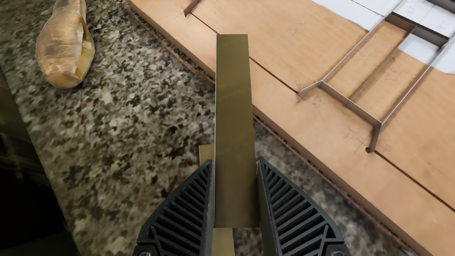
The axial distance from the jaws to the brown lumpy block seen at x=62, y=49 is 14 cm.
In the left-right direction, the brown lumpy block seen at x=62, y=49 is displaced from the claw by 18 cm to the left.
